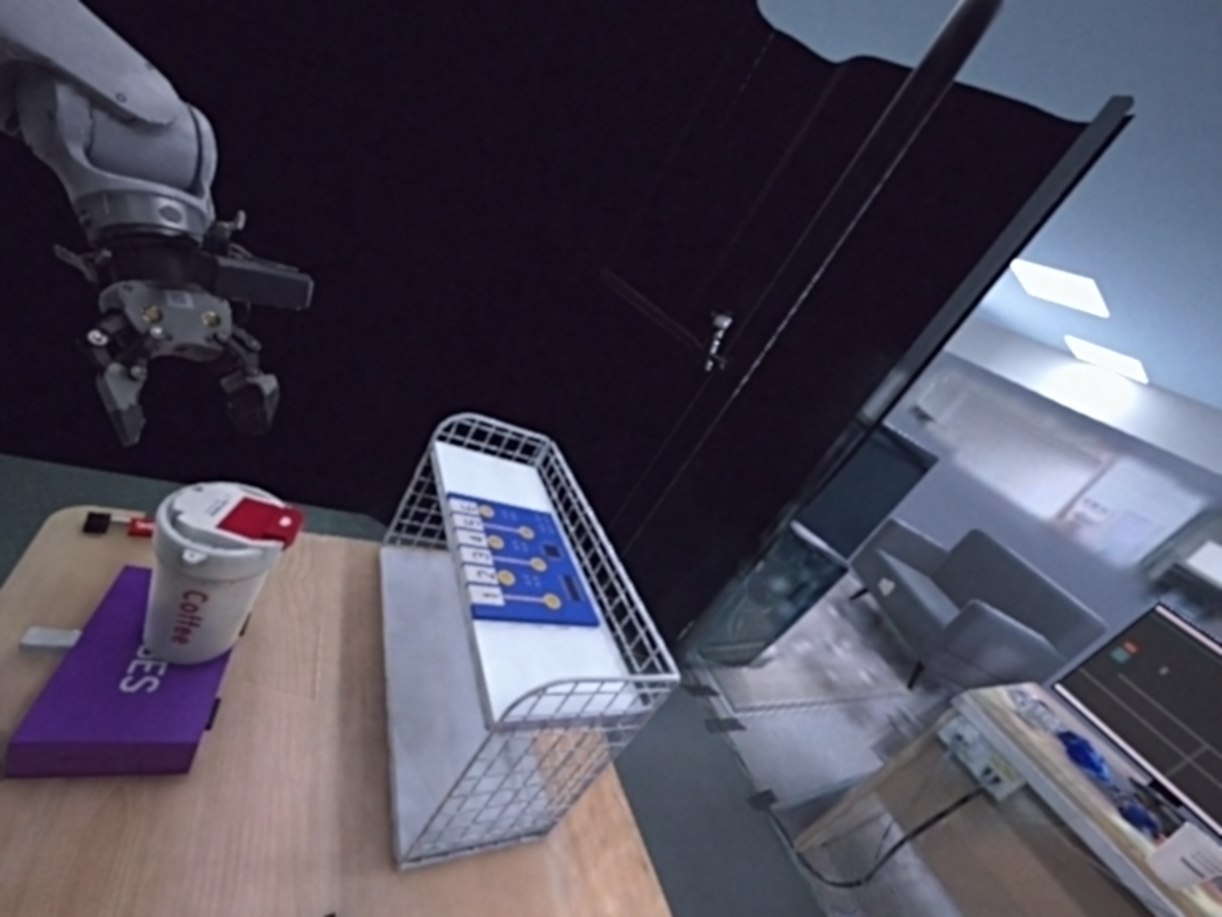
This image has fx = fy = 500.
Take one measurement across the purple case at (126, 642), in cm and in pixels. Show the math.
Real size ≈ 18.4 cm
Edge pixels: (110, 776), (136, 567)
Size in pixels = √((136 − 110)² + (776 − 567)²) = 211 px
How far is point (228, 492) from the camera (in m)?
0.426
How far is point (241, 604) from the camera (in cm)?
43.2
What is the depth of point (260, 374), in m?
0.446
